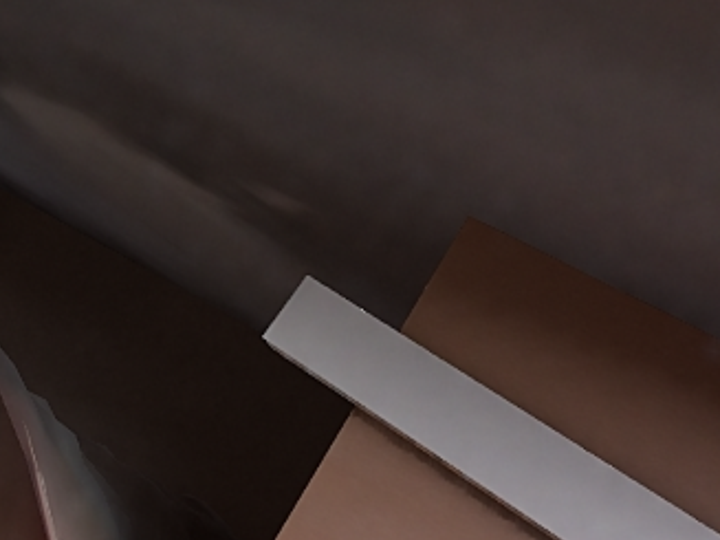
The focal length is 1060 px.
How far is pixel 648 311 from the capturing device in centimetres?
49.8

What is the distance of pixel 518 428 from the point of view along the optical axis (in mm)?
471

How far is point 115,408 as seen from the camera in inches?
55.06

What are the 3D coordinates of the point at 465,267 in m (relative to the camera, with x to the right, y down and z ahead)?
(0.051, -0.001, 0.523)

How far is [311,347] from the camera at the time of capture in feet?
1.654

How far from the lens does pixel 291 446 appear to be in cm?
133.3

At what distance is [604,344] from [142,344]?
101.6cm

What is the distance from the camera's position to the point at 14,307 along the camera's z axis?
1.486 metres

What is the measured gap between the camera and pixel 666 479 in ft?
1.541

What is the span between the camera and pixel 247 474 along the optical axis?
1330 mm

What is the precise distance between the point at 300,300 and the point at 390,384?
6.2 centimetres

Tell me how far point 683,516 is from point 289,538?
6.82 inches

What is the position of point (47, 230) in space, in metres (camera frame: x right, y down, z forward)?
(-0.455, -0.058, 1.521)

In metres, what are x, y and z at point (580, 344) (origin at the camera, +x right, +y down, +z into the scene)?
(0.101, 0.035, 0.498)

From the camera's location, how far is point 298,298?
0.514 m
